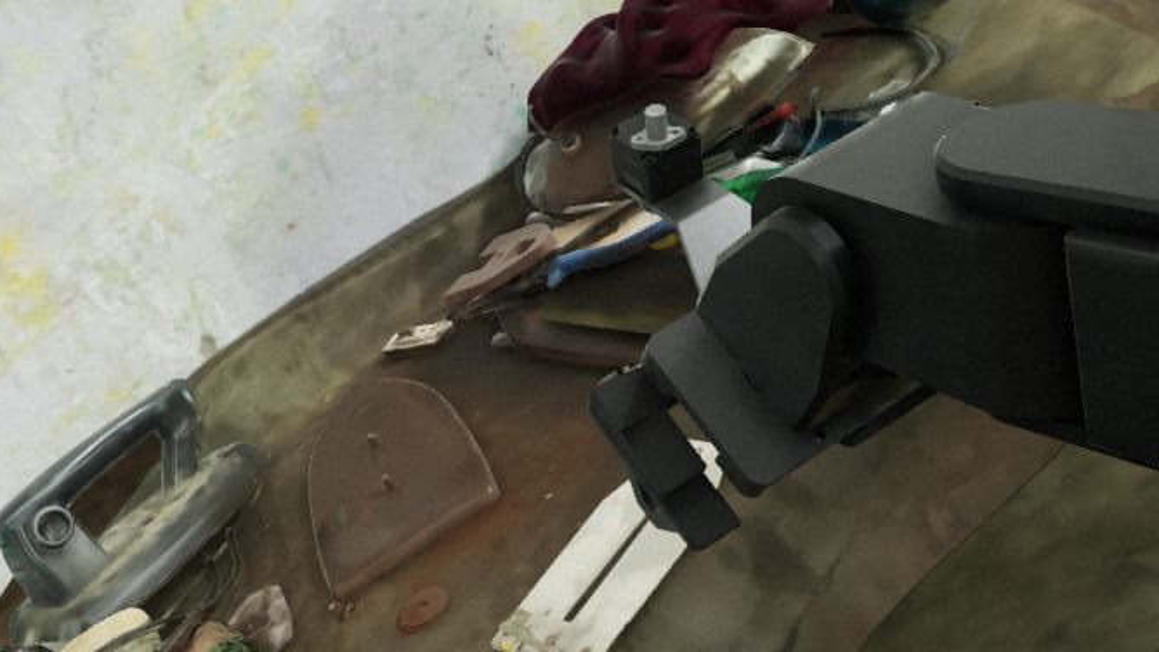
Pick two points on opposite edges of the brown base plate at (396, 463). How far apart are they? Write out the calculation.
Physical size ≈ 12.1 cm
Edges: (310, 515), (460, 419)
Apparent size = sqrt((460 - 310)^2 + (515 - 419)^2) = 178 px
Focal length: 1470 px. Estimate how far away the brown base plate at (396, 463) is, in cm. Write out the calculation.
Distance from the camera = focal length * physical size / apparent size = 1470 * 12.1 / 178 = 99.9 cm
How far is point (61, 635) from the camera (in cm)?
97.9
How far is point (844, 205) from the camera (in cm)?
40.4
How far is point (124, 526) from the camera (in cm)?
107.1
